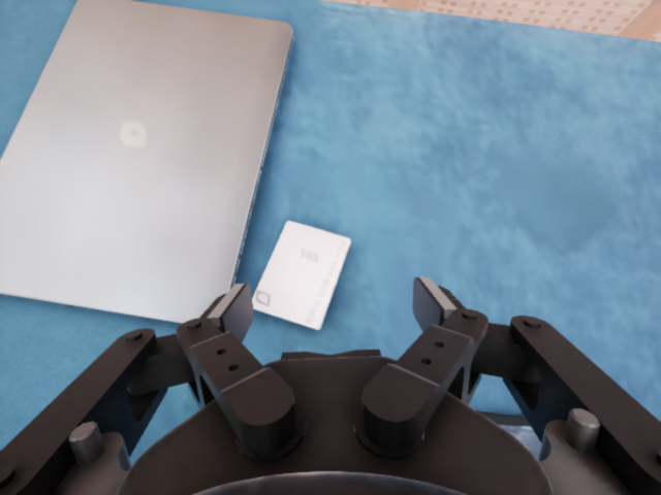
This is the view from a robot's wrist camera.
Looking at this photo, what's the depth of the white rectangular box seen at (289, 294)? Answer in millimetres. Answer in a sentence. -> In camera coordinates, the white rectangular box seen at (289, 294) has a depth of 210 millimetres.
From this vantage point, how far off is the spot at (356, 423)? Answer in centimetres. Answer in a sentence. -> Along the camera's viewing axis, the spot at (356, 423) is 6.2 centimetres out.
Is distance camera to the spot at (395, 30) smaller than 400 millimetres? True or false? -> True
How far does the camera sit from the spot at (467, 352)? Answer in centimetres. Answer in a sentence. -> The distance from the camera to the spot at (467, 352) is 8.1 centimetres.
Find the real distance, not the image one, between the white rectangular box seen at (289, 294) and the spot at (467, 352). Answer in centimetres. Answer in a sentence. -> The distance separating the white rectangular box seen at (289, 294) and the spot at (467, 352) is roughly 14.7 centimetres.
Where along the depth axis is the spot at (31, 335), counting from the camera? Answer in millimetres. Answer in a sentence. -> The spot at (31, 335) has a depth from the camera of 219 millimetres.
